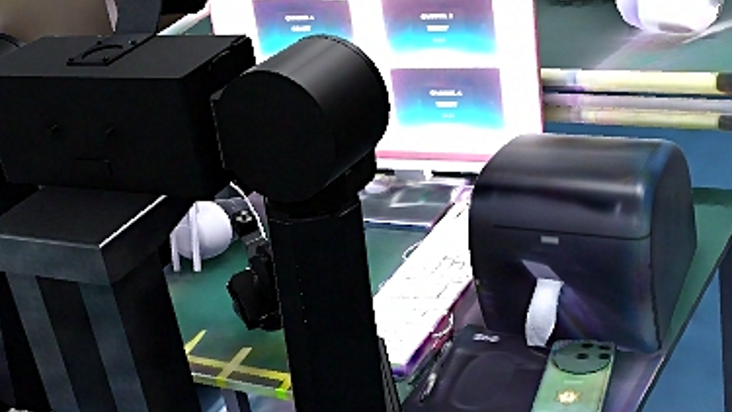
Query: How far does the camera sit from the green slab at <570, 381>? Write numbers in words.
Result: one hundred forty-two centimetres
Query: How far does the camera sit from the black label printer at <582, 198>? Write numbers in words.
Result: one hundred forty-six centimetres
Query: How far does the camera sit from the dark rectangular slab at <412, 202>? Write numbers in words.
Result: one hundred ninety-three centimetres
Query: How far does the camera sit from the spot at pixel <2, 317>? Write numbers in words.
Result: one hundred thirty-seven centimetres
